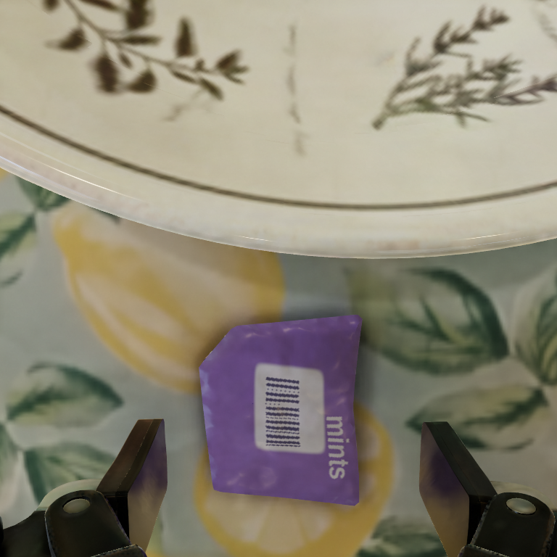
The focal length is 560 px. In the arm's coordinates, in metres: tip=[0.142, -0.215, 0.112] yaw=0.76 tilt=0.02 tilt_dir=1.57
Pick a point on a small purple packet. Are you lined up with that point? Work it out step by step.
Small purple packet: pixel (307, 365)
Where the gripper would land: (288, 403)
Offset right in the image ≈ 0.006 m
Offset up in the image ≈ 0.014 m
Image right, in the arm's axes = (cos(yaw), sin(yaw)) = (cos(0.76), sin(0.76)) = (0.725, 0.689)
Image up, in the arm's axes = (-sin(yaw), cos(yaw)) = (-0.689, 0.725)
Move = offset right · image right + offset up · image up = 0.006 · (0.725, 0.689) + 0.014 · (-0.689, 0.725) = (-0.005, 0.014) m
Goal = tip + move = (0.142, -0.215) + (-0.005, 0.014) = (0.137, -0.201) m
Length of the move = √((-0.005)² + 0.014²) = 0.015 m
Lined up (within 0.02 m)? 0.015 < 0.02, so yes
